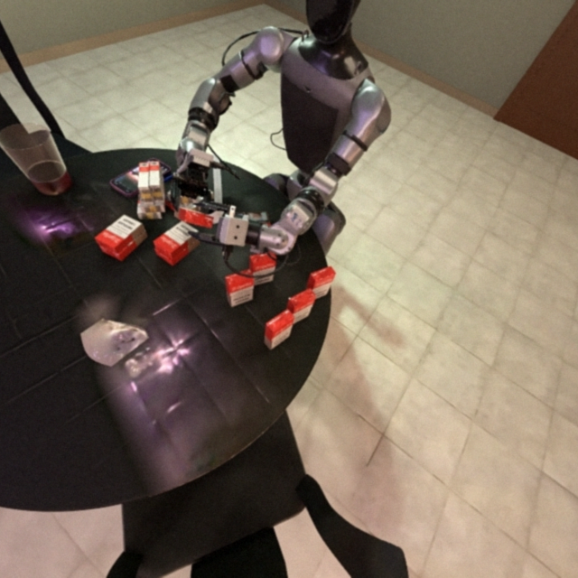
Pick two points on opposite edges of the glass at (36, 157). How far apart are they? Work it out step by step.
Real span ≈ 10.1 cm
Opposite edges: (22, 170), (55, 142)
Span in pixels = √((55 - 22)² + (170 - 142)²) = 43 px
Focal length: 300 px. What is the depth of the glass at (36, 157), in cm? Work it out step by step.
Depth = focal length × real span / span in pixels = 300 × 10.1 / 43 = 70.5 cm
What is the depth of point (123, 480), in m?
0.489
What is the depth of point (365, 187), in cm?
212.6
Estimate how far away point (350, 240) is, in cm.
185.1
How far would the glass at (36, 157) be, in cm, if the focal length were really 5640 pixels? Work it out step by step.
Depth = focal length × real span / span in pixels = 5640 × 10.1 / 43 = 1324.7 cm
